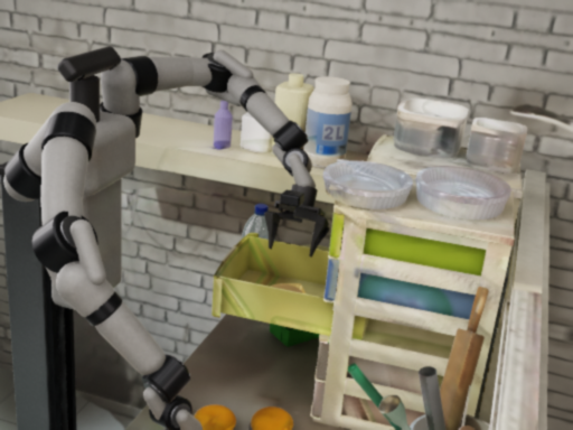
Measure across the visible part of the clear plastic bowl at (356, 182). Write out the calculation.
Physical size ≈ 16.5 cm
Edges: (323, 178), (409, 190)
Apparent size = sqrt((409 - 323)^2 + (190 - 178)^2) = 87 px
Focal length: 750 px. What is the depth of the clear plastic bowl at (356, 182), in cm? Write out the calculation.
Distance = focal length * physical size / apparent size = 750 * 16.5 / 87 = 142.2 cm
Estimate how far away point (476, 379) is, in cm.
147.4
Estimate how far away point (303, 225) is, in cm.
232.5
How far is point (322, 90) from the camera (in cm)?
196.4
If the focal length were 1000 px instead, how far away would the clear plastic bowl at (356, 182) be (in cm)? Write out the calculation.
Distance = focal length * physical size / apparent size = 1000 * 16.5 / 87 = 189.7 cm
